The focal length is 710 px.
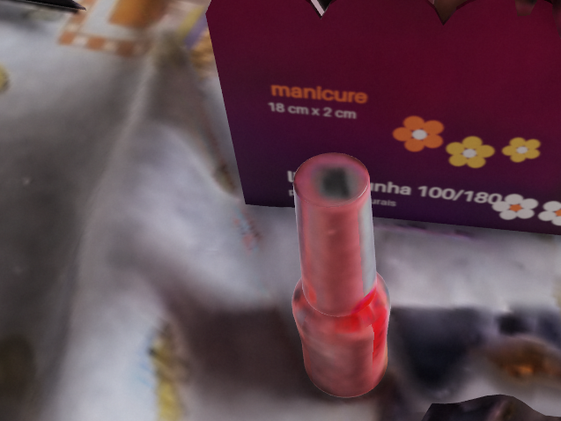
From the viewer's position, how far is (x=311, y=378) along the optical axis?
0.181 m

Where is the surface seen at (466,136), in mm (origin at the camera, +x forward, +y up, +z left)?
(178, 18, -47)

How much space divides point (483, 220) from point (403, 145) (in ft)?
0.127

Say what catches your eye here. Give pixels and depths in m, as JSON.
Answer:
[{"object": "pink polish bottle", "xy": [353, 347], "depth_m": 0.160}]

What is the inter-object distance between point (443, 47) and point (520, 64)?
1.7 centimetres

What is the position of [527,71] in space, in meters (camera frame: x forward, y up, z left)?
(0.158, 0.031, -0.055)

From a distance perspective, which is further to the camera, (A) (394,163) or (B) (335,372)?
(A) (394,163)

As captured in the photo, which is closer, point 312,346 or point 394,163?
point 312,346

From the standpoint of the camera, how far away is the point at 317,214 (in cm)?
13.3

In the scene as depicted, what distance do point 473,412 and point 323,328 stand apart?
1.72 inches

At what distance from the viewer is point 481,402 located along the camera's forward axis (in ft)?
0.549

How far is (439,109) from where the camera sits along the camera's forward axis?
17.2 centimetres

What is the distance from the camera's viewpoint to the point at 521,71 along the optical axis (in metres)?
0.158

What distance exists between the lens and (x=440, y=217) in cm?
20.8

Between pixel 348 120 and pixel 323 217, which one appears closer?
pixel 323 217

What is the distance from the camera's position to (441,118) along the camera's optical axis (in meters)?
0.175

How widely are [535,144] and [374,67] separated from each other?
0.150 feet

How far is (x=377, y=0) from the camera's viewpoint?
15.0 centimetres
